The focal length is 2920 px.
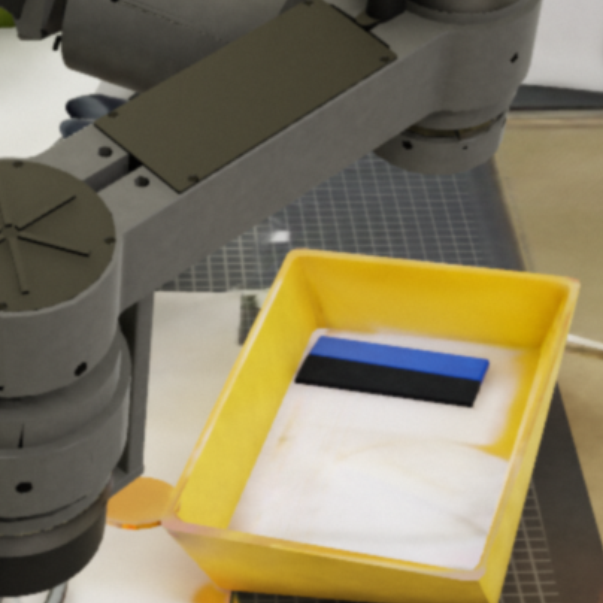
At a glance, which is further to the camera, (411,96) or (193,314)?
(193,314)

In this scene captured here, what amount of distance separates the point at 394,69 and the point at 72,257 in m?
0.17

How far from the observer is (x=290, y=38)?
118.1 cm

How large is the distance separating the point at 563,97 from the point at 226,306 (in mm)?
374

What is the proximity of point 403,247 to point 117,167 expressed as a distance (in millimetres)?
661

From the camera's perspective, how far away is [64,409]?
111.3 cm

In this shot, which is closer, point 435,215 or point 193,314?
point 193,314

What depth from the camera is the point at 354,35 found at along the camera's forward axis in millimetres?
1185

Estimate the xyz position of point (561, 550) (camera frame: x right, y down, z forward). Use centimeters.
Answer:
(13.2, 12.6, 148.3)

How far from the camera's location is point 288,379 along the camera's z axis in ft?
5.23

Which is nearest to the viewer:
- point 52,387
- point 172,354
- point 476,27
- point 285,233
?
point 52,387

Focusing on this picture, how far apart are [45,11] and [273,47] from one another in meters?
0.16

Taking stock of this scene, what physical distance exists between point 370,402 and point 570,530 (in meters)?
0.14

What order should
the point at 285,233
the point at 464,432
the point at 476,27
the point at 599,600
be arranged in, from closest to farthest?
the point at 476,27 < the point at 599,600 < the point at 464,432 < the point at 285,233

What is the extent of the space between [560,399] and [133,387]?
0.47 m

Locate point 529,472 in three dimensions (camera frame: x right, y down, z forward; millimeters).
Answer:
(116, 87, 1490)

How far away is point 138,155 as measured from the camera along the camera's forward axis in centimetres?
112.7

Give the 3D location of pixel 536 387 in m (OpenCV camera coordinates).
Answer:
(0.123, 0.045, 1.530)

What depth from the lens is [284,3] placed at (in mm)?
1263

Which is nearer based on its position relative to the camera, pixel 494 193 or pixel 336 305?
pixel 336 305

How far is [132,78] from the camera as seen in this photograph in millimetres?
1288

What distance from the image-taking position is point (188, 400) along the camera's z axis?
160.8 centimetres

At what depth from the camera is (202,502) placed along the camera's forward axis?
144.3 cm
